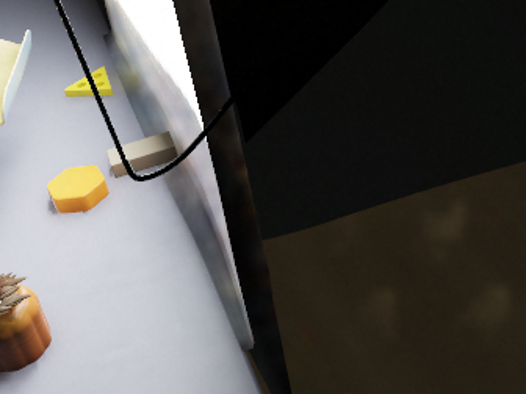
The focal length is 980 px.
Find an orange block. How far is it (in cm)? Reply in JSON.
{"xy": [88, 193], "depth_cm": 82.7}
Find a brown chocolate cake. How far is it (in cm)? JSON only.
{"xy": [0, 338], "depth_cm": 67.2}
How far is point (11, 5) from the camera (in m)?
1.214
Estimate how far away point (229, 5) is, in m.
0.748
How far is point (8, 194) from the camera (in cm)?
87.7
